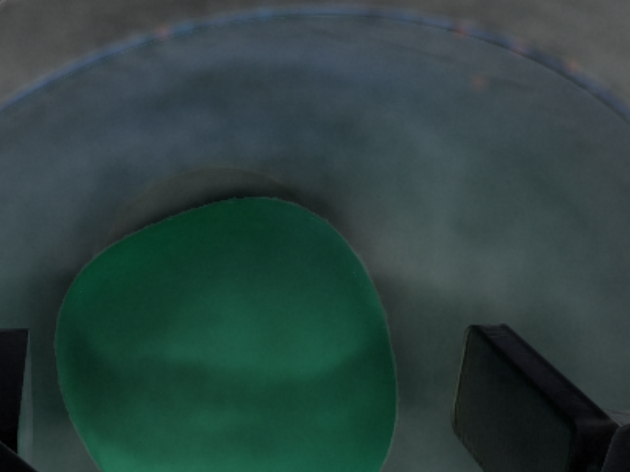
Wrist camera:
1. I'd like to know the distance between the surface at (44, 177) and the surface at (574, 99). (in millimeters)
90 mm
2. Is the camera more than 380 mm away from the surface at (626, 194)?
no
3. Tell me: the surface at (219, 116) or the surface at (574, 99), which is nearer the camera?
the surface at (574, 99)
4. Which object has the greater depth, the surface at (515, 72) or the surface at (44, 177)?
the surface at (44, 177)
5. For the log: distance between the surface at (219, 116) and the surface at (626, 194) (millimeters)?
69 mm
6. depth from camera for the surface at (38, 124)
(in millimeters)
150 mm
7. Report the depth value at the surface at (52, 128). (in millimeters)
155 mm
